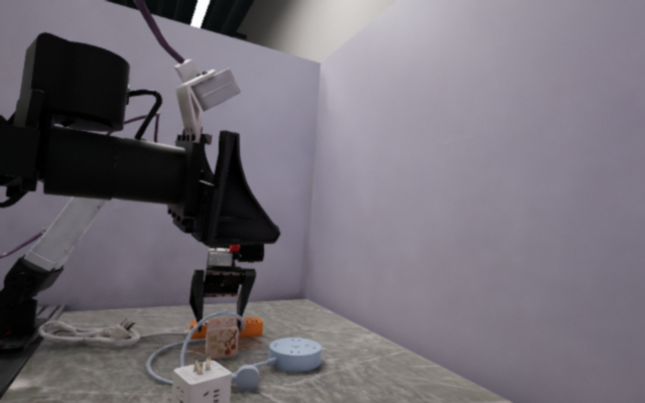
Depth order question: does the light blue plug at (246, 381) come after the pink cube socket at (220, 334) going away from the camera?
No.
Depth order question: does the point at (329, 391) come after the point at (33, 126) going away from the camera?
Yes.
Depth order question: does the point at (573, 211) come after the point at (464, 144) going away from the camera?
No.
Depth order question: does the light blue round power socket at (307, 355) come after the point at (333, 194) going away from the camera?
No.
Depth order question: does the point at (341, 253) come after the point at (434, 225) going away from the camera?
Yes.
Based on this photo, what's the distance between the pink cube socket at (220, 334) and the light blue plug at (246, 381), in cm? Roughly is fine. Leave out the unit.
15
